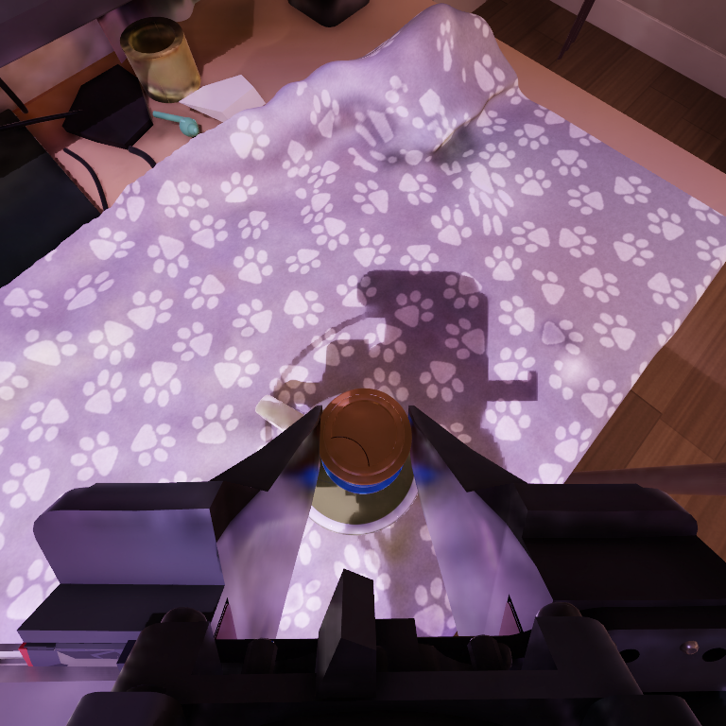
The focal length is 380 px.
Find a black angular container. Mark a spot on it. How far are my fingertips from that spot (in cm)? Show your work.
Where the fingertips would meet: at (363, 418), depth: about 14.0 cm
Black angular container: at (112, 124), depth: about 38.9 cm
Ahead = object depth - fingertip depth = 38.9 - 14.0 = 24.9 cm
Right of the fingertips: about -25.8 cm
Down from the fingertips: about -26.7 cm
Straight-line distance = sqrt(ahead^2 + right^2 + down^2) = sqrt(24.9^2 + (-25.8)^2 + (-26.7)^2) = 44.7 cm
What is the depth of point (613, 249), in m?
0.35
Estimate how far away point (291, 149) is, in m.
0.36
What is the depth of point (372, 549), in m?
0.27
